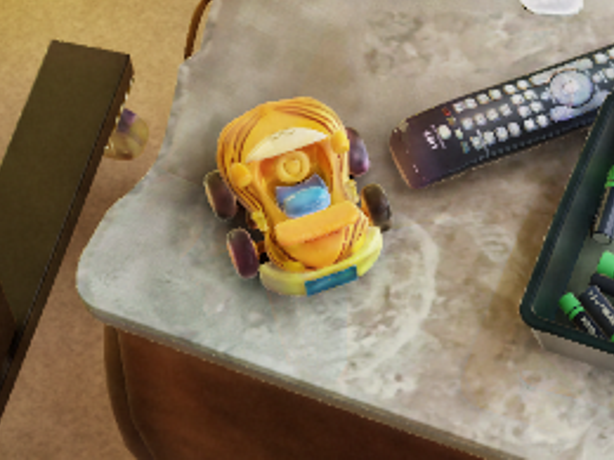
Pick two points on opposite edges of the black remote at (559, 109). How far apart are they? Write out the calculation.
True span ≈ 4.6 cm
Endpoints: (544, 68), (569, 136)
Span in pixels = sqrt((569 - 544)^2 + (136 - 68)^2) = 72 px
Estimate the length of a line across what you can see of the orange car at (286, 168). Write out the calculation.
True span ≈ 12.1 cm
Endpoints: (262, 103), (332, 289)
Span in pixels = sqrt((332 - 262)^2 + (289 - 103)^2) = 199 px
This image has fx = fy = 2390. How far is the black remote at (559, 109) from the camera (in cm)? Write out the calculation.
Depth = focal length * true span / span in pixels = 2390 * 4.6 / 72 = 152.7 cm
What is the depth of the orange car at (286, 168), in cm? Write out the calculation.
Depth = focal length * true span / span in pixels = 2390 * 12.1 / 199 = 145.3 cm
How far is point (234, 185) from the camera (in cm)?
139.3
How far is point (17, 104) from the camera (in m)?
2.169
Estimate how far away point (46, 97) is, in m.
2.008
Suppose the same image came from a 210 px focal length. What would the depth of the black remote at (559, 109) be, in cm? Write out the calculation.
Depth = focal length * true span / span in pixels = 210 * 4.6 / 72 = 13.4 cm
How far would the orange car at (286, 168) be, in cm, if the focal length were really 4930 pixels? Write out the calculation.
Depth = focal length * true span / span in pixels = 4930 * 12.1 / 199 = 299.8 cm
